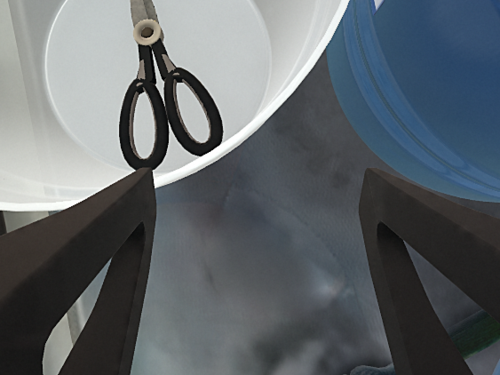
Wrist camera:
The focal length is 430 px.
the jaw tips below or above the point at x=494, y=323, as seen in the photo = Above.
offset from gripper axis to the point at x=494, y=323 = 21.2 centimetres to the right; 24.8 centimetres down.
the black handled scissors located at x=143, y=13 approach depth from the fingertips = 29.5 centimetres.
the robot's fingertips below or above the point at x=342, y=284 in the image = Above.
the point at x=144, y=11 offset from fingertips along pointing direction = 29.7 centimetres.
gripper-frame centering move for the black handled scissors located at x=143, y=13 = 8.8 centimetres to the left; 2.7 centimetres down.
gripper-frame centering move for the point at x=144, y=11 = 8.7 centimetres to the left; 2.6 centimetres down.
